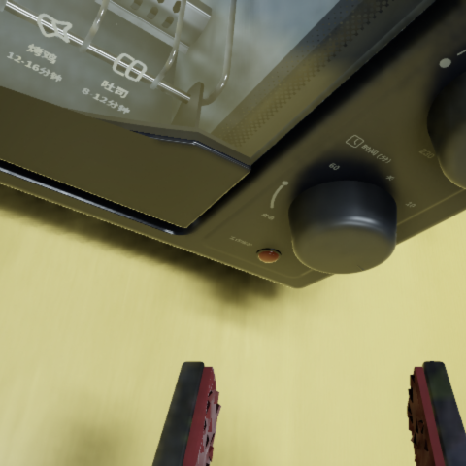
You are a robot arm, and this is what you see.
The gap from the gripper tips to pixel (366, 438) is around 13.9 cm.
Pixel (449, 249) lies to the gripper's right.
The along-axis distance from the fingertips to pixel (449, 249) works out to 22.6 cm.
